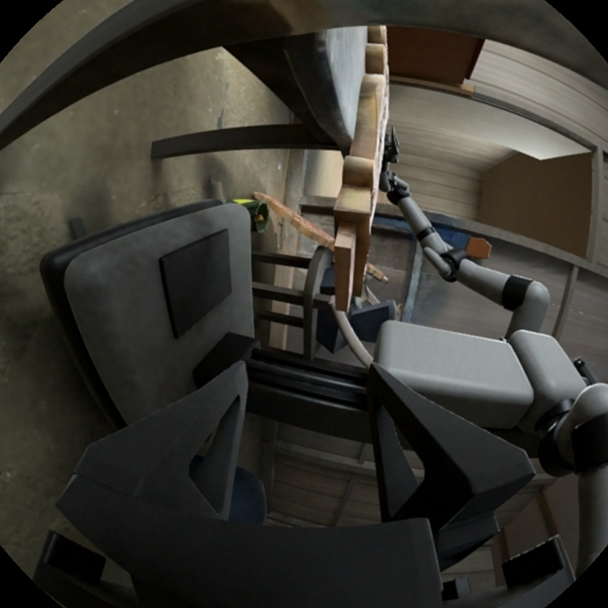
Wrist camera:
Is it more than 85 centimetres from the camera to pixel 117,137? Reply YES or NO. NO.
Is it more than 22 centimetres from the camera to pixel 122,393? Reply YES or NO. YES.
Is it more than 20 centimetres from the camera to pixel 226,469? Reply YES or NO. NO.
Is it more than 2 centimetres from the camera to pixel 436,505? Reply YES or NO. YES.
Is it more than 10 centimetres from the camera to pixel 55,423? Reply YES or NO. YES.
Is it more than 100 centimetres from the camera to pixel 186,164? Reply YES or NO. NO.
